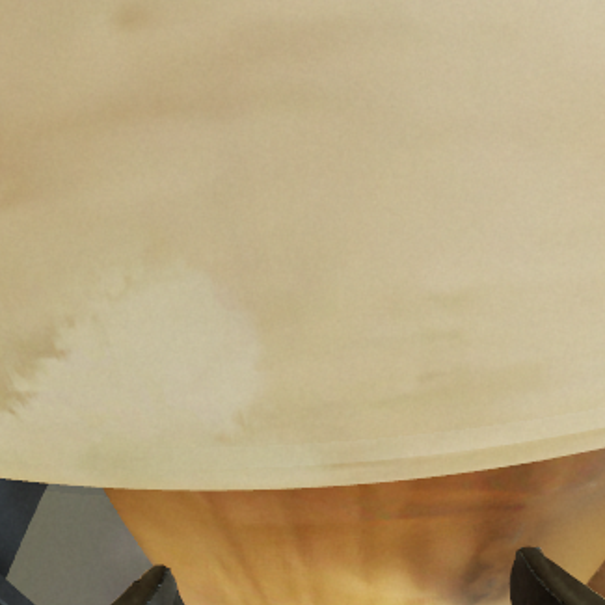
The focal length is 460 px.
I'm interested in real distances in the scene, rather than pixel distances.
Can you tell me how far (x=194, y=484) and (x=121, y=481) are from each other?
1.8 cm

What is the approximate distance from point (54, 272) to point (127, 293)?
15 mm

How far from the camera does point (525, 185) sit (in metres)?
0.068

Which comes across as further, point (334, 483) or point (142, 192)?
point (334, 483)

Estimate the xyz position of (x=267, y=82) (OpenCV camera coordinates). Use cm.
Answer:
(-0.6, -3.2, 6.3)

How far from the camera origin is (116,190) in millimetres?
72

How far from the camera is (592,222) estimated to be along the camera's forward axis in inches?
2.78

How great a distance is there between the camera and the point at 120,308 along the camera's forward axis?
0.270 feet

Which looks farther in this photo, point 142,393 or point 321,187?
point 142,393

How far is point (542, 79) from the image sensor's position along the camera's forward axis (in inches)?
2.35

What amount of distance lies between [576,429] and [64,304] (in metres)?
0.111

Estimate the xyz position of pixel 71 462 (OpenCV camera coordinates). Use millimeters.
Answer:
(-56, 38, 97)

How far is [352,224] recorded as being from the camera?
2.89 inches

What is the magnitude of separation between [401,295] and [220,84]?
4.6 cm

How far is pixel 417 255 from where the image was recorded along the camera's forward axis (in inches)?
2.97

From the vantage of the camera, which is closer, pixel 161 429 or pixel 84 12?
pixel 84 12

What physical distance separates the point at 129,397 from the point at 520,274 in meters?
0.082

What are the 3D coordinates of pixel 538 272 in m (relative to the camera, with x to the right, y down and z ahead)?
(0.043, -0.006, 0.076)

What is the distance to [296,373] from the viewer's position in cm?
8.8

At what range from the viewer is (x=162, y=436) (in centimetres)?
9.7

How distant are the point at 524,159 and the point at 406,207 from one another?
0.021m
